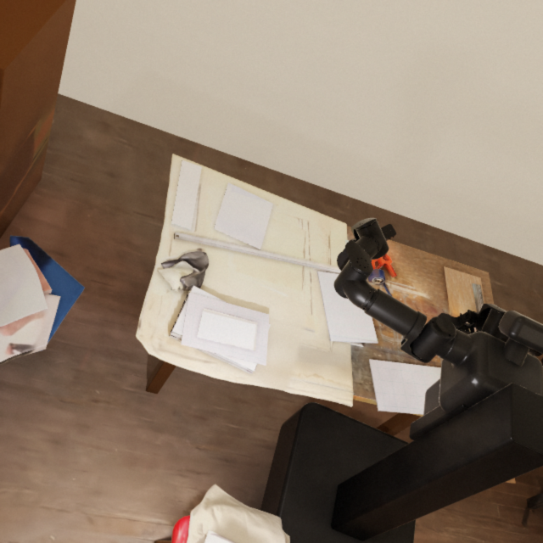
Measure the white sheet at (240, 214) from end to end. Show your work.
Actual size ≈ 20.0 cm
Endpoints: (220, 205), (267, 226)
Size in the image = √((267 - 220)² + (226 - 205)²) = 51 px
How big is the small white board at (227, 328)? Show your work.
Actual size ≈ 19.8 cm
Endpoints: (200, 322), (256, 336)
Size in the image = √((256 - 200)² + (336 - 322)²) = 58 px
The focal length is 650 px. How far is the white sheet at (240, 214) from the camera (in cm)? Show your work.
Distance from the camera = focal length × actual size / size in the image = 650 × 20.0 / 51 = 254.9 cm
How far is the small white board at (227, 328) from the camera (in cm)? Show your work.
Distance from the camera = focal length × actual size / size in the image = 650 × 19.8 / 58 = 221.9 cm
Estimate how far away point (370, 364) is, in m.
2.41
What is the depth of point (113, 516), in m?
2.46
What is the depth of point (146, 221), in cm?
327.5
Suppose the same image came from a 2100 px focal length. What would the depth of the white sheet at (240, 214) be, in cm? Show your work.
Distance from the camera = focal length × actual size / size in the image = 2100 × 20.0 / 51 = 823.5 cm
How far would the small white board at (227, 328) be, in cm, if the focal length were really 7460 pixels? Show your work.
Distance from the camera = focal length × actual size / size in the image = 7460 × 19.8 / 58 = 2546.7 cm
